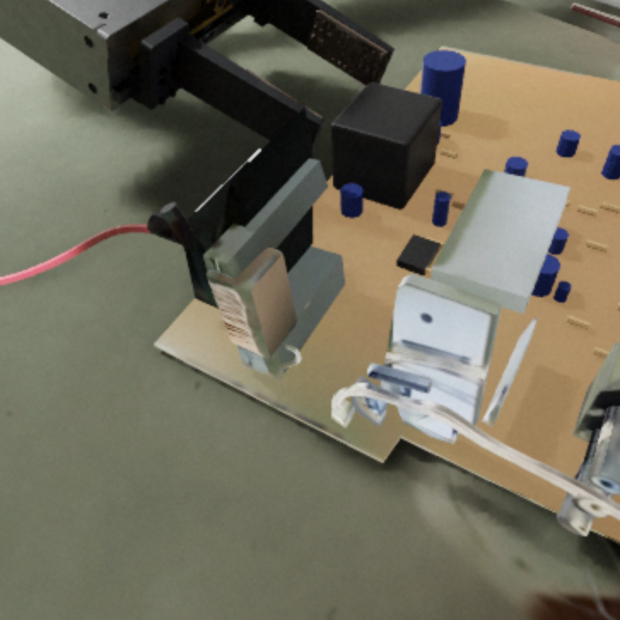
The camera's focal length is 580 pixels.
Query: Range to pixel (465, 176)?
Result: About 310 mm.
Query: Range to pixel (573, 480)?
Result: About 172 mm.
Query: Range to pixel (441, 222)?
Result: About 285 mm.
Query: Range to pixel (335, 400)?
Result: About 216 mm.
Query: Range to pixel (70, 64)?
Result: About 266 mm.
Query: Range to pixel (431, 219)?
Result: About 291 mm.
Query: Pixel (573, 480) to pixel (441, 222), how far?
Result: About 146 mm.
